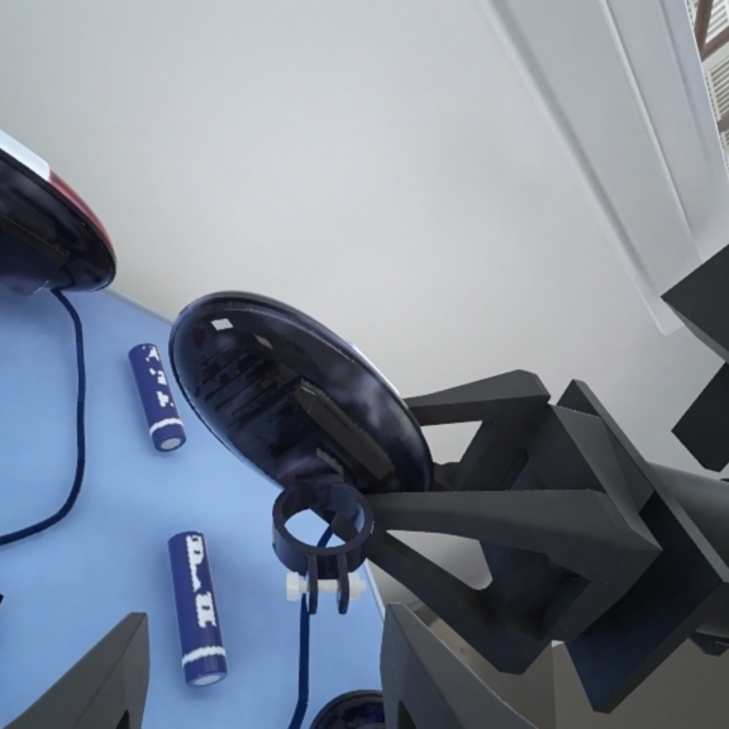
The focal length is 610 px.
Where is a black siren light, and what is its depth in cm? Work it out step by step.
Pixel: (223, 367)
Edge pixels: (193, 299), (387, 493)
Span in pixels = √((387 − 193)² + (493 − 299)²) = 274 px
Real span ≈ 8.2 cm
Distance from the camera = focal length × real span / span in pixels = 610 × 8.2 / 274 = 18.3 cm
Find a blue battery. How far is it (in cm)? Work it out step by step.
Pixel: (193, 644)
Edge pixels: (182, 531), (208, 685)
Span in pixels = √((208 − 182)² + (685 − 531)²) = 156 px
Real span ≈ 5.1 cm
Distance from the camera = focal length × real span / span in pixels = 610 × 5.1 / 156 = 19.9 cm
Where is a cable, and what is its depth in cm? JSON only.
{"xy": [29, 532], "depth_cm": 18.3}
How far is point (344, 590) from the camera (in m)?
0.138
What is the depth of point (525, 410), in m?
0.225
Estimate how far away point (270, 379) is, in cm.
16.9
